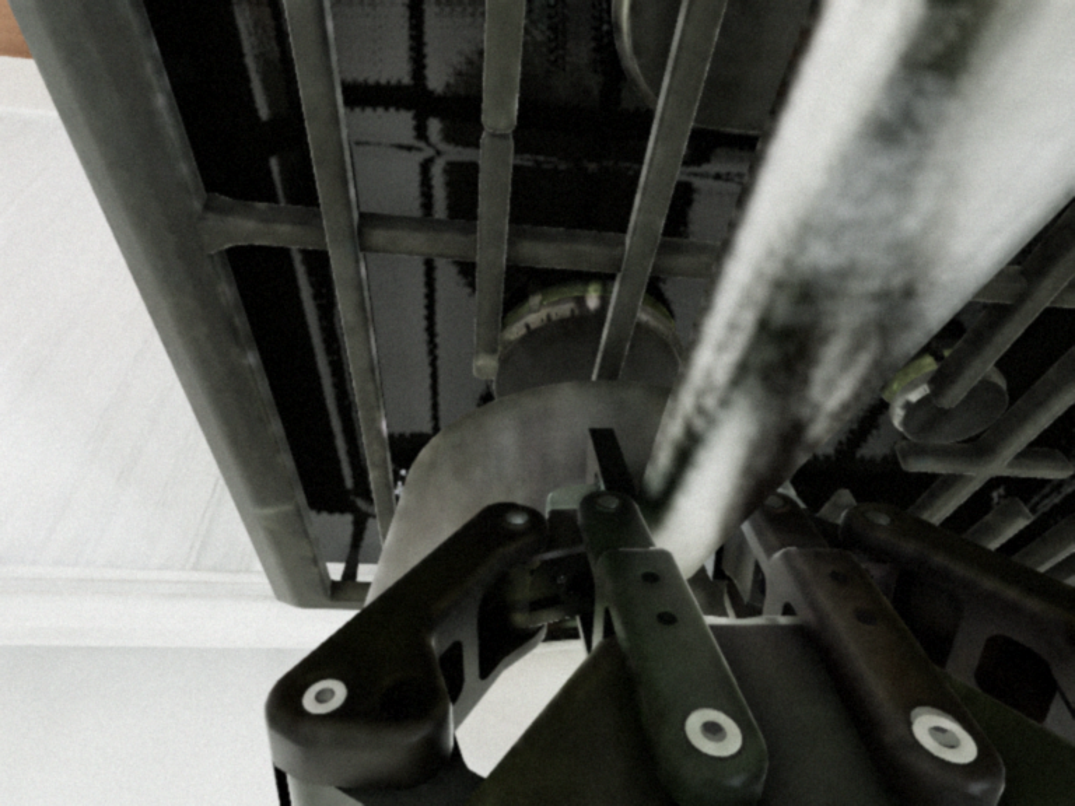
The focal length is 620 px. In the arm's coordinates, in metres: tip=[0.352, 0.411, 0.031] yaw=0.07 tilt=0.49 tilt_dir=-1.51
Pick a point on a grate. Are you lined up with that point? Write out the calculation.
Grate: pixel (125, 165)
Spot straight below the gripper: (612, 257)
Gap right in the picture ~ -0.153 m
Gap up in the picture ~ 0.040 m
Picture right, in the arm's axes = (cos(yaw), sin(yaw)) = (cos(0.07), sin(0.07)) = (0.998, 0.070)
Picture up, in the arm's axes = (-sin(yaw), cos(yaw)) = (-0.070, 0.998)
Move = gap right * picture right + gap up * picture up = -0.153 * (0.998, 0.070) + 0.040 * (-0.070, 0.998) = (-0.155, 0.029) m
New position = tip + move = (0.352, 0.411) + (-0.155, 0.029) = (0.197, 0.440) m
Length of the move = sqrt((-0.155)**2 + 0.029**2) = 0.158 m
Lined up (within 0.02 m)? 0.158 >= 0.02, so no
